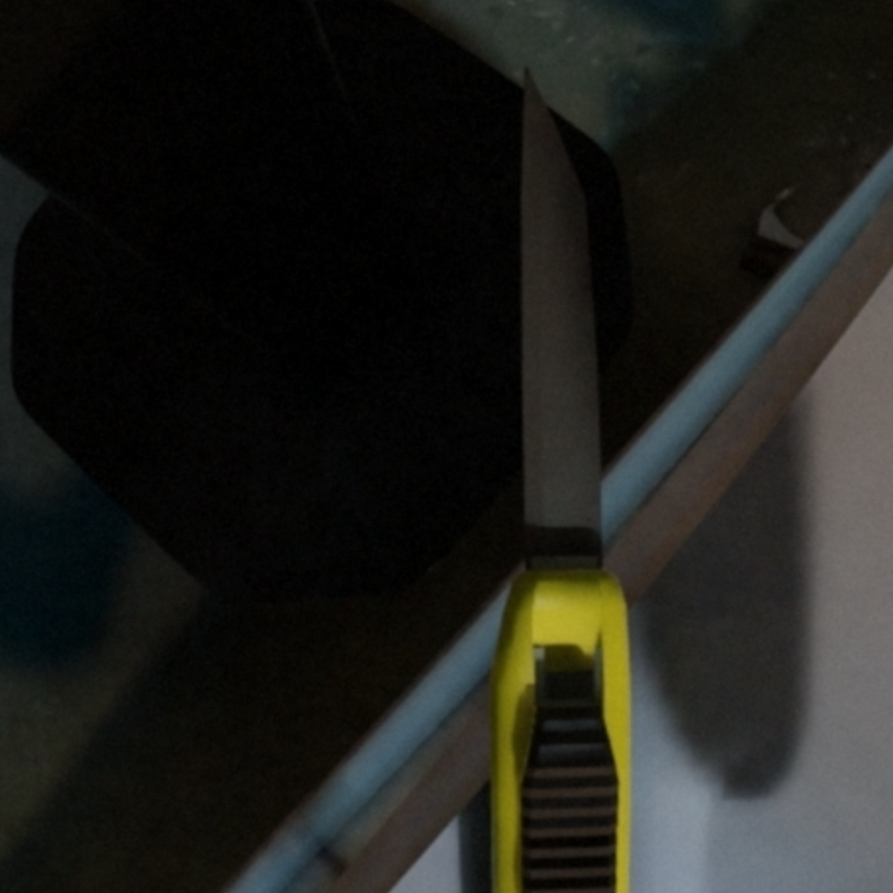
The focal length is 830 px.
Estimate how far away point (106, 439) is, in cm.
68.5
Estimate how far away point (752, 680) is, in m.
0.096
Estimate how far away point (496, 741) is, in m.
0.087
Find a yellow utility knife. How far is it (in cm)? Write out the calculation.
Position in the image: (561, 796)
Edges: (489, 691), (630, 696)
Apparent size = √((630 − 489)² + (696 − 691)²) = 141 px
Actual size ≈ 1.5 cm
Distance = focal length × actual size ÷ apparent size = 830 × 1.5 ÷ 141 = 8.8 cm
